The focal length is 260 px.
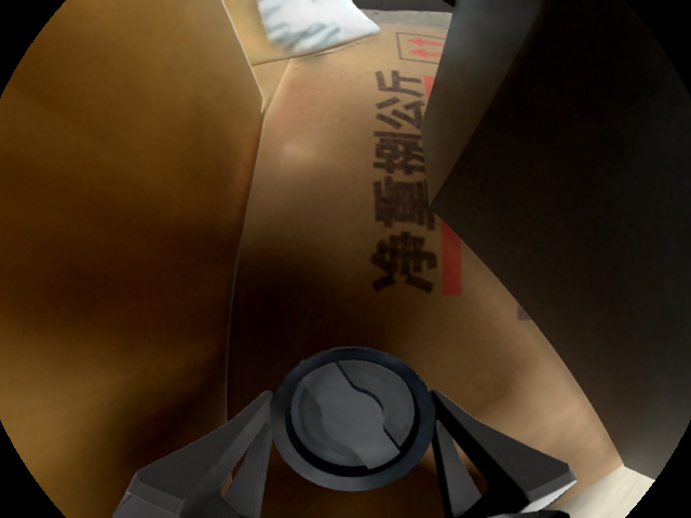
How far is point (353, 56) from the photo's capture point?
0.972 feet

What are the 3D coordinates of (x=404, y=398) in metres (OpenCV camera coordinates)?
(0.029, 0.069, 0.115)

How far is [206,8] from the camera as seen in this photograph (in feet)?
0.35

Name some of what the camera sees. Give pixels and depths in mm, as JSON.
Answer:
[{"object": "round cap", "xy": [371, 416], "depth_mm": 109}]

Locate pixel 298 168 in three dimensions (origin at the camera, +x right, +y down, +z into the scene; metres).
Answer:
(-0.049, -0.094, 0.259)

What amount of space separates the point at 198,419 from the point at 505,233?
263 millimetres

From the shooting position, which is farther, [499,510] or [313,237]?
[313,237]

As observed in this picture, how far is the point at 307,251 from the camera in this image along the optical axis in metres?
0.24

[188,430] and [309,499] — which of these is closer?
[188,430]

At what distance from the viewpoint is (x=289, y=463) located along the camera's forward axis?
0.315 feet

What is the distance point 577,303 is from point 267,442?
7.67 inches

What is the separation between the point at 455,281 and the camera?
0.749ft

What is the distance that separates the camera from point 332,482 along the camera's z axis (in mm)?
94

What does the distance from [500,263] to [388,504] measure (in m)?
0.26

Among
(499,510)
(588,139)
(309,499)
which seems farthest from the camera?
(309,499)

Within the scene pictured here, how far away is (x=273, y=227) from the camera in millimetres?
247

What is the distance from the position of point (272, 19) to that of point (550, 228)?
35.1 cm

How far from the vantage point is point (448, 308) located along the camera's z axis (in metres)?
0.22
